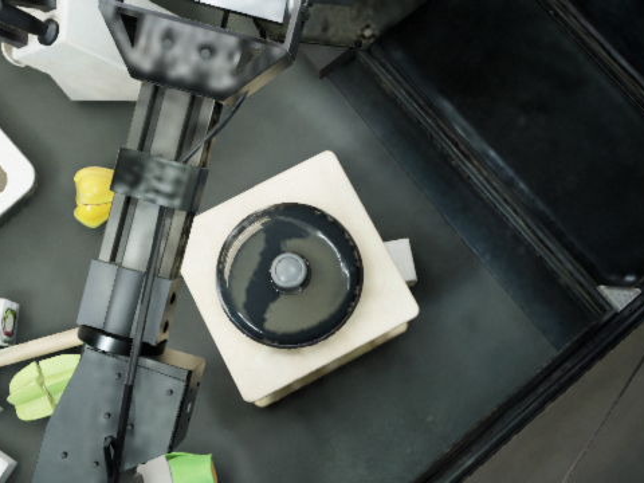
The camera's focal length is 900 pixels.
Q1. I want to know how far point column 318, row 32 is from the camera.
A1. Roughly 81.5 centimetres.

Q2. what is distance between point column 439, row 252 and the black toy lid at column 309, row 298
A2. Roughly 17.9 centimetres.

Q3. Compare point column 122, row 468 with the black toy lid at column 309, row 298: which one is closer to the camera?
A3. Point column 122, row 468.

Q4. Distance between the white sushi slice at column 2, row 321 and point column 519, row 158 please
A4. Roughly 48.1 centimetres.

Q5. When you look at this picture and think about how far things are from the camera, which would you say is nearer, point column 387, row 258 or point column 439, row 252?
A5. Point column 387, row 258.

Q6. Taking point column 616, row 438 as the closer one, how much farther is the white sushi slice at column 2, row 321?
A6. Roughly 30.4 centimetres.

